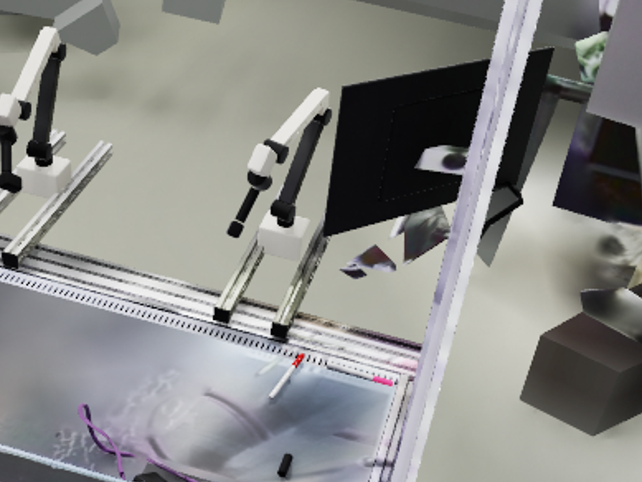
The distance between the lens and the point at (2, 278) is 1.88 m.
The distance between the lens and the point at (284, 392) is 1.72 m.
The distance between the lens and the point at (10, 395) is 1.65 m.
